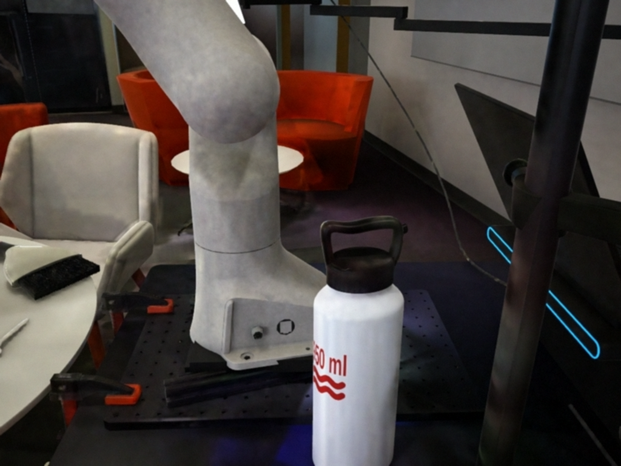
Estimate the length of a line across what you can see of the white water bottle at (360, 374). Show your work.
Actual size: about 8.7 cm
Edge pixels: (313, 374), (399, 375)
Size in the image = sqrt((399 - 313)^2 + (375 - 374)^2) = 86 px
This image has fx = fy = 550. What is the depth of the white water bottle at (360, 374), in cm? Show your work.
Depth = focal length * actual size / size in the image = 550 * 8.7 / 86 = 55.6 cm
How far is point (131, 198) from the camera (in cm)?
193.9
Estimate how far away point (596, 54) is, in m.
0.353
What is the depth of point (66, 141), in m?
1.940
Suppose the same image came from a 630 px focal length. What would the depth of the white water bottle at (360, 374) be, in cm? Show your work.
Depth = focal length * actual size / size in the image = 630 * 8.7 / 86 = 63.7 cm
